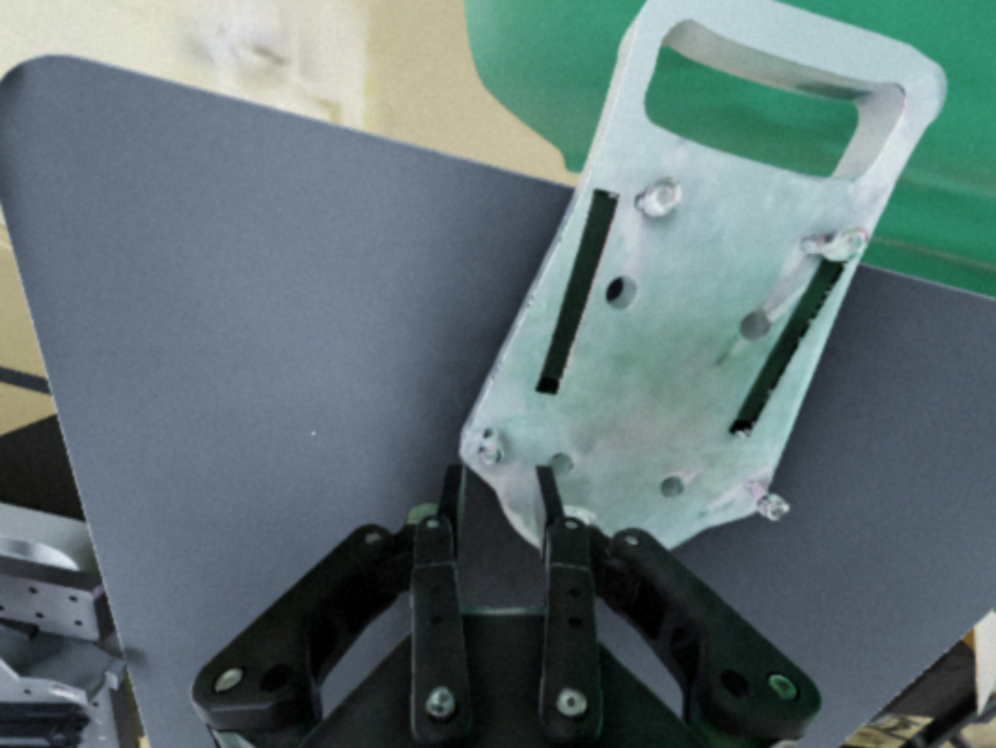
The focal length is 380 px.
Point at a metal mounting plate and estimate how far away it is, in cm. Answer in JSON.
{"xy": [610, 372], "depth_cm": 19.9}
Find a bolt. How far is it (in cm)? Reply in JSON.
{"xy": [825, 245], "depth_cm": 15.7}
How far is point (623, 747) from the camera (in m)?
0.07
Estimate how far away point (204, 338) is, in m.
0.21
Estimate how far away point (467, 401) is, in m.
0.23
